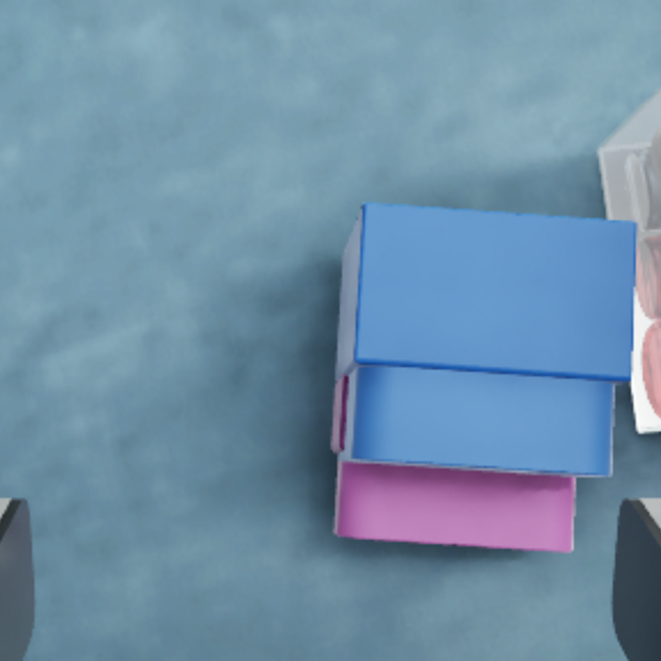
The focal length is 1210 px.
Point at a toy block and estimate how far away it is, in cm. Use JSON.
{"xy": [437, 382], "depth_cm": 27.0}
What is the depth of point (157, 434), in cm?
32.8
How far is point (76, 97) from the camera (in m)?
0.340
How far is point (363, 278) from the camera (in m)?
0.271
